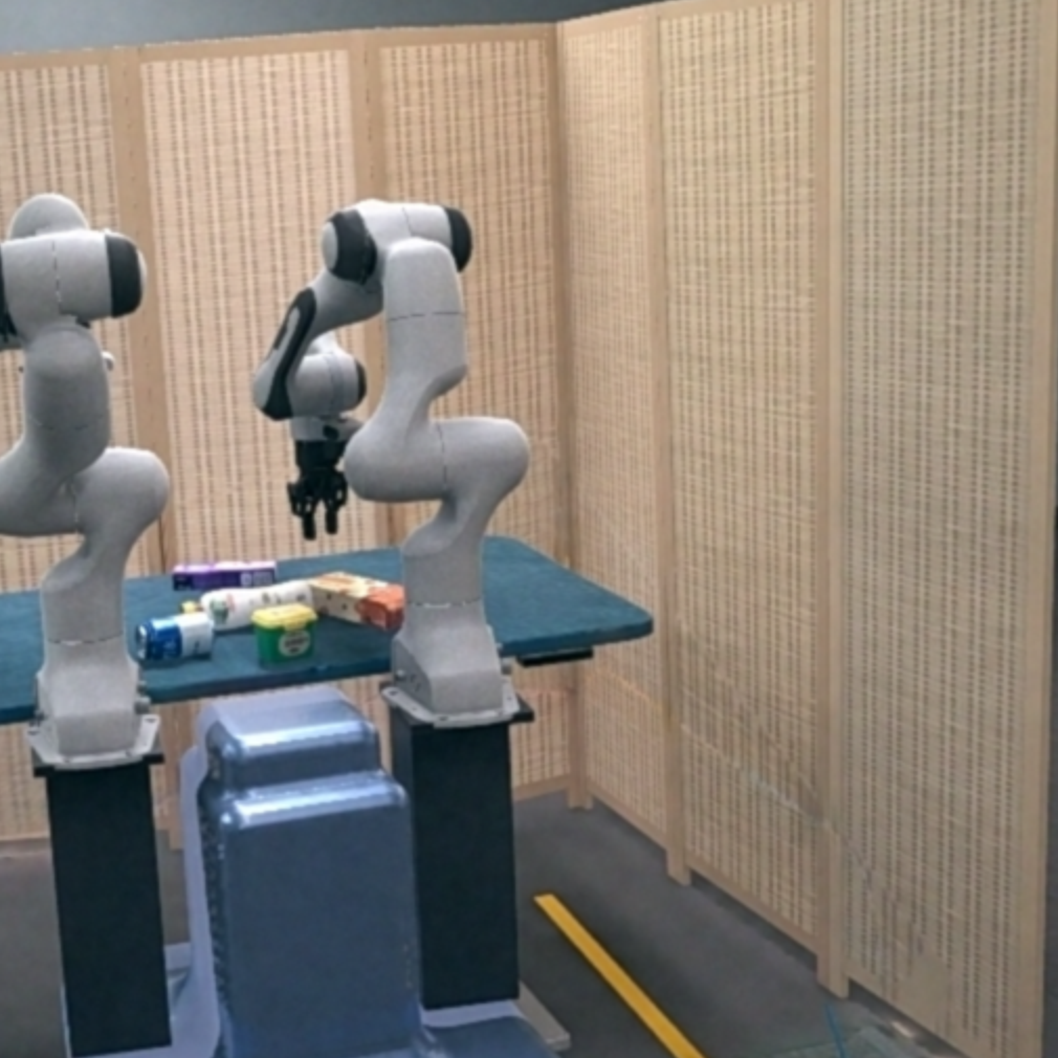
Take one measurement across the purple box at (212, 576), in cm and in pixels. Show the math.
Physical size ≈ 18.8 cm
Endpoints: (172, 578), (276, 573)
Size in the image = sqrt((276 - 172)^2 + (578 - 573)^2) = 104 px
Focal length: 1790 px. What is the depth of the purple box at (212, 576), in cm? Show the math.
Depth = focal length * physical size / size in the image = 1790 * 18.8 / 104 = 323.6 cm
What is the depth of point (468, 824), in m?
2.49
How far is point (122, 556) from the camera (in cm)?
237.9
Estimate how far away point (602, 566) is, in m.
3.84
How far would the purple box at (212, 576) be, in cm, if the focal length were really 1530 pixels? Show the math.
Depth = focal length * physical size / size in the image = 1530 * 18.8 / 104 = 276.6 cm
